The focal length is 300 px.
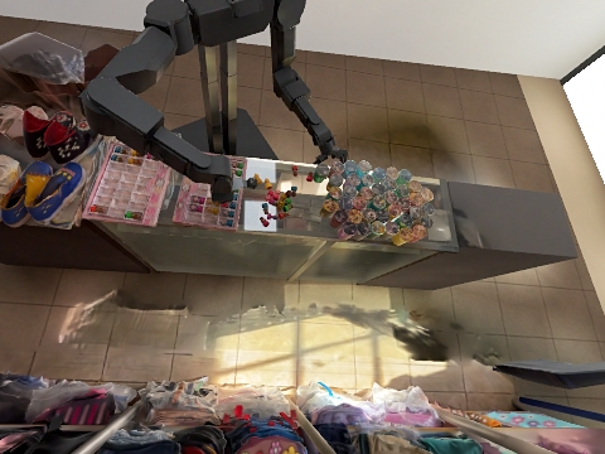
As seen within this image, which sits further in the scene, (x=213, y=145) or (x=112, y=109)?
(x=213, y=145)

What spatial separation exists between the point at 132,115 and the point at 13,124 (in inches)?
23.99

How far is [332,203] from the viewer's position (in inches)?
41.16

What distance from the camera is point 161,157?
2.397ft

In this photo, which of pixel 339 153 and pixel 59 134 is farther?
pixel 339 153

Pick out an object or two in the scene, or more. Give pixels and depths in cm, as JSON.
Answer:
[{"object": "silver bag", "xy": [24, 66], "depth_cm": 147.1}, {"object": "pink grid tray", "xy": [120, 186], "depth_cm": 96.1}, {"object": "blue shoes", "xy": [44, 204], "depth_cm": 81.2}]

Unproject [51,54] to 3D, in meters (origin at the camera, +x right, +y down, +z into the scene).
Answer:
(-1.347, -0.923, 1.507)

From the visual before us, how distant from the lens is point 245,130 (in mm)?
1958

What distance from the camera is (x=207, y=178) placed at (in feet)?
2.546

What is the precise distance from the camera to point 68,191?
89.2cm

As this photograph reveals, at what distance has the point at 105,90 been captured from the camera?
25.92 inches

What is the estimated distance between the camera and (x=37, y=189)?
0.814 meters

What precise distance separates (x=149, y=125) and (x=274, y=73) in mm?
788

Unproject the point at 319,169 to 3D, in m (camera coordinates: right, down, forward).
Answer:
(0.059, -0.204, 1.081)

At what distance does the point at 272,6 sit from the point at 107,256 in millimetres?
1259

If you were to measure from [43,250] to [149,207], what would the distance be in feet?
2.547

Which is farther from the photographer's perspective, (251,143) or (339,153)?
(251,143)

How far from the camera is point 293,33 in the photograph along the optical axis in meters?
1.112
